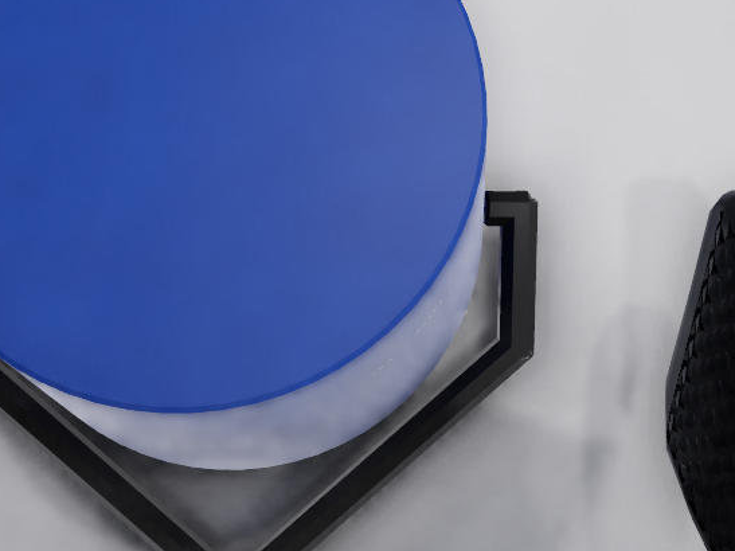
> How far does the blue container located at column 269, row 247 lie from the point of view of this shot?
~57 millimetres.
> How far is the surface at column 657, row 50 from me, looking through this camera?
~93 millimetres.
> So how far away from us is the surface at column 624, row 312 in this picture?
~93 millimetres.
